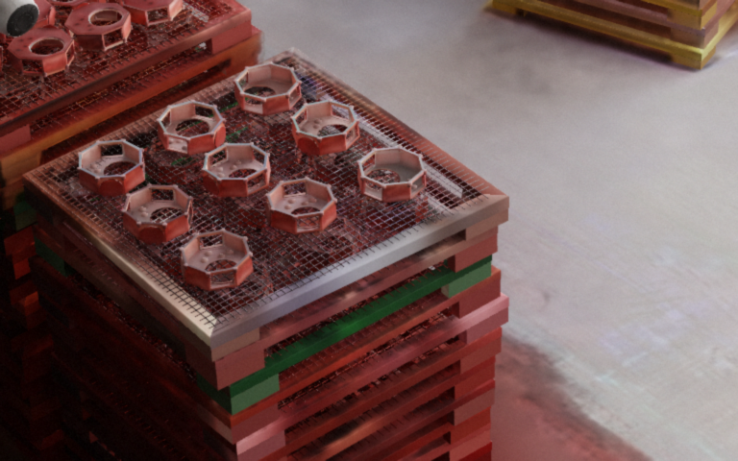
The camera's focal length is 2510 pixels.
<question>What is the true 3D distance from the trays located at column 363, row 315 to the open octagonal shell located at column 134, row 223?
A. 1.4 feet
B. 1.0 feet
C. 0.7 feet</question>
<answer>A</answer>
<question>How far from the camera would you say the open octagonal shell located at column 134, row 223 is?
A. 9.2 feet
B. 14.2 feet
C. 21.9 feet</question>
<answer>B</answer>
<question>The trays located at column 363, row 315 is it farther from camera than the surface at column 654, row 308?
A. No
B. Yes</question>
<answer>A</answer>
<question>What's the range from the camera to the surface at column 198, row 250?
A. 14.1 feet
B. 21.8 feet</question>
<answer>A</answer>
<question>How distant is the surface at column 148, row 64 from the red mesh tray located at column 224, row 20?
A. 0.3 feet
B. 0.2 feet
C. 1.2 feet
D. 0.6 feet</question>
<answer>D</answer>
